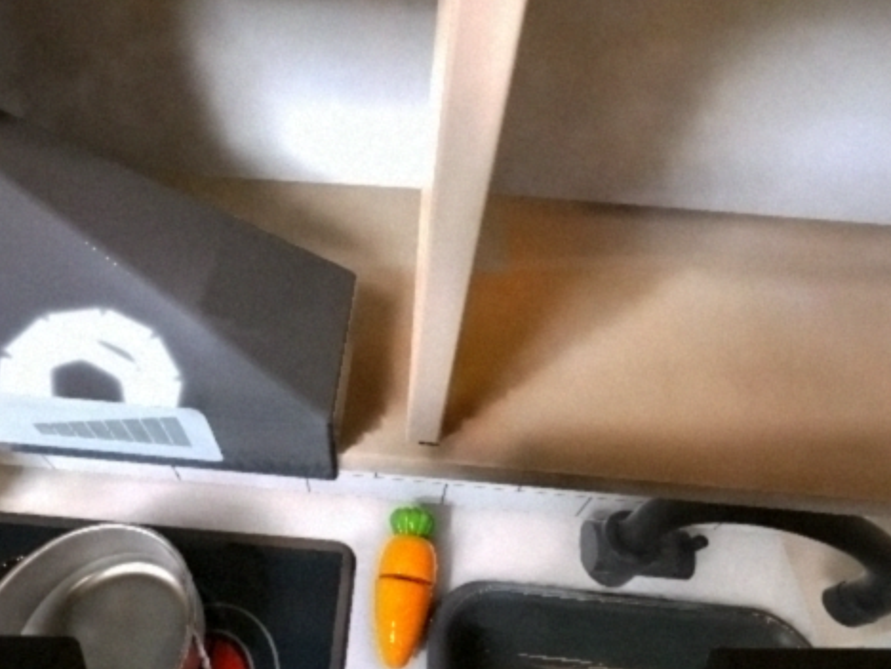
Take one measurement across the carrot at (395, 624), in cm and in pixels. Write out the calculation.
Actual size ≈ 2.9 cm
Opposite edges: (375, 624), (424, 624)
Size in pixels = 424 - 375 = 49 px
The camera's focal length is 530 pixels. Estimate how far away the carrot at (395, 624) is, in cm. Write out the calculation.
Depth = focal length * actual size / size in pixels = 530 * 2.9 / 49 = 31.4 cm
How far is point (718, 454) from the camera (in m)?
0.129
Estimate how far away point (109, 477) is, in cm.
40.3
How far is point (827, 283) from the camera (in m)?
0.168
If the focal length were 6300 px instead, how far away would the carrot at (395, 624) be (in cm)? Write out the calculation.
Depth = focal length * actual size / size in pixels = 6300 * 2.9 / 49 = 372.9 cm
